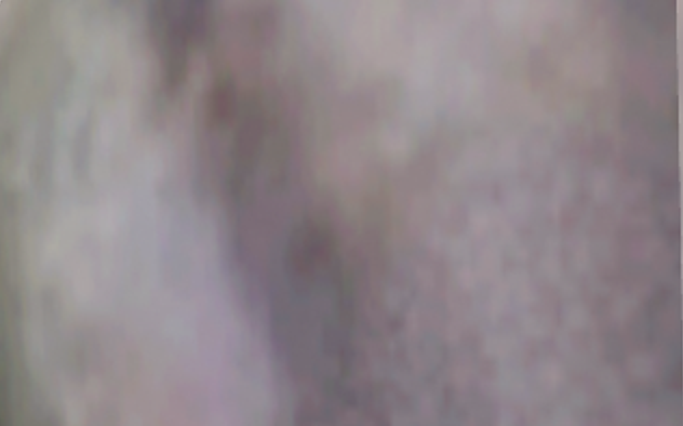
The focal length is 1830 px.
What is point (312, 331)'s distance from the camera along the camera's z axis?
0.639 meters

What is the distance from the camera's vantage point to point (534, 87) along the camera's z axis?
0.575 metres

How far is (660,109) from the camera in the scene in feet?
1.794

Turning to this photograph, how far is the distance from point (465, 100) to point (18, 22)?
0.226m

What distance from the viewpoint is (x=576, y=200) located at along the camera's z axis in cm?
56.7

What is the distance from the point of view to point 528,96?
57.6cm

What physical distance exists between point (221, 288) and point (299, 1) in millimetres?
110

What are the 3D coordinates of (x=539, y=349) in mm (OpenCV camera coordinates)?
(62, 43, 578)

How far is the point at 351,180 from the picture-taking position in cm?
62.4

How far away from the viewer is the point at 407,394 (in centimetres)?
61.3

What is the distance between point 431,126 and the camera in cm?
60.1

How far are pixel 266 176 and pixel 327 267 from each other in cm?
4.2

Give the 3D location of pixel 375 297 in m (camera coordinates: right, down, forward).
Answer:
(0.011, 0.029, 0.620)

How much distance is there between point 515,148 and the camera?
1.904 feet

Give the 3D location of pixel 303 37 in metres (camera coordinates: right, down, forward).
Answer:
(-0.013, -0.061, 0.635)
